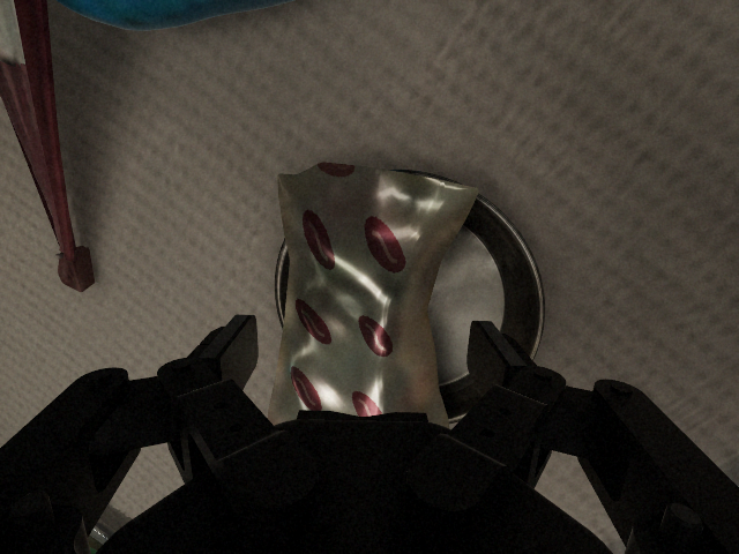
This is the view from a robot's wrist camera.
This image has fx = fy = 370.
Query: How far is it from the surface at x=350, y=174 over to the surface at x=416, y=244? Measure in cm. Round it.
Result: roughly 4 centimetres
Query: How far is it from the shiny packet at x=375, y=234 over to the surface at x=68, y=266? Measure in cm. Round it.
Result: roughly 23 centimetres
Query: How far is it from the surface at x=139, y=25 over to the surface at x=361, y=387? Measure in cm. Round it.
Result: roughly 20 centimetres
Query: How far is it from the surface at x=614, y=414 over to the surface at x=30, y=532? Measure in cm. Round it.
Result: roughly 12 centimetres
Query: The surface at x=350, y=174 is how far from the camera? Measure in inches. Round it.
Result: roughly 6 inches
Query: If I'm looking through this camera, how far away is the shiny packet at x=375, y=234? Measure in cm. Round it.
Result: roughly 15 centimetres
